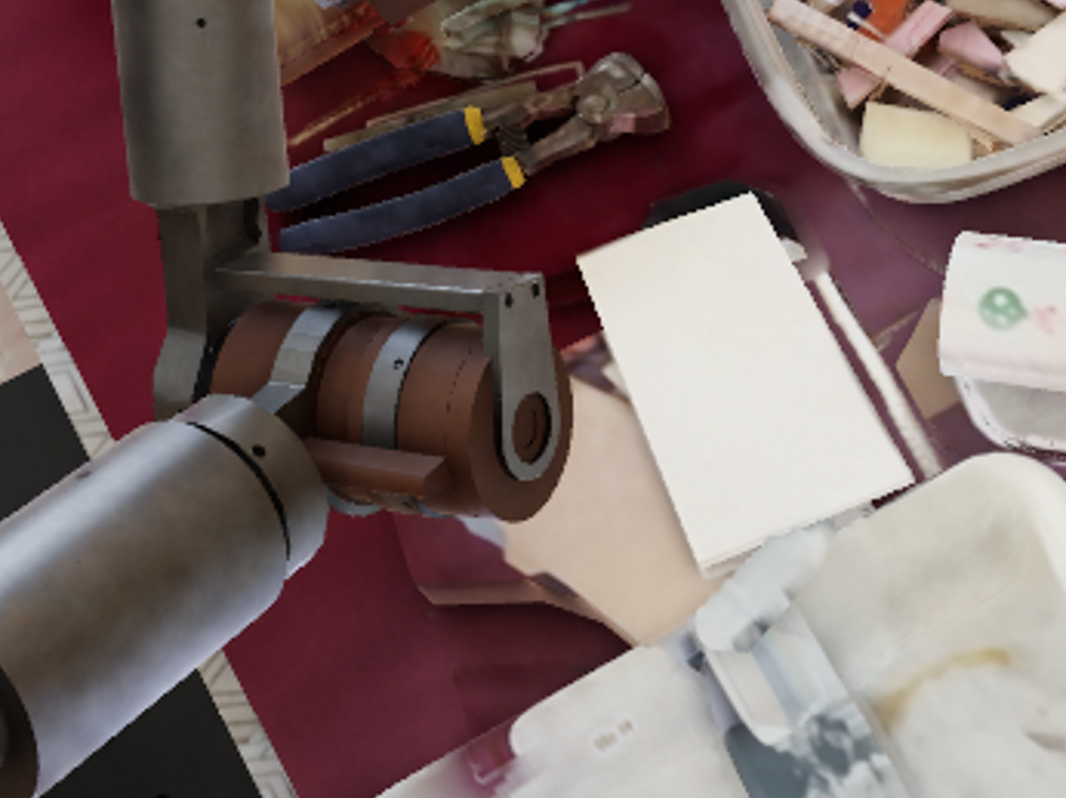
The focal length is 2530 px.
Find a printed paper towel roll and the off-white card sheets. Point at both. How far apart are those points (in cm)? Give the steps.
Printed paper towel roll: at (990, 325), depth ≈ 111.8 cm
Off-white card sheets: at (759, 469), depth ≈ 113.9 cm
Difference across the image ≈ 11.9 cm
Depth difference = 113.9 − 111.8 = 2.1 cm
Distance = √(difference across the image² + depth difference²) = √(11.9² + 2.1²) = 12.1 cm
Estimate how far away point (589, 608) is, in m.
1.159
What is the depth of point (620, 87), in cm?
127.2
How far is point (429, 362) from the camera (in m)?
0.848
